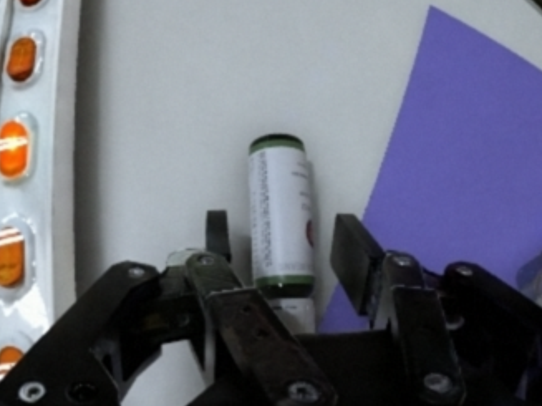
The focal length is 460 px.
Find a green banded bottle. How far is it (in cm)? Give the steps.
Pixel: (292, 246)
Opposite edges: (252, 234), (313, 232)
Apparent size = √((313 - 252)² + (234 - 232)²) = 61 px
Real size ≈ 2.3 cm
Depth = focal length × real size / apparent size = 460 × 2.3 / 61 = 17.3 cm
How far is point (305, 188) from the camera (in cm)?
17.7
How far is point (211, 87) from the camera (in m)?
0.210
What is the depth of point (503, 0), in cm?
23.5
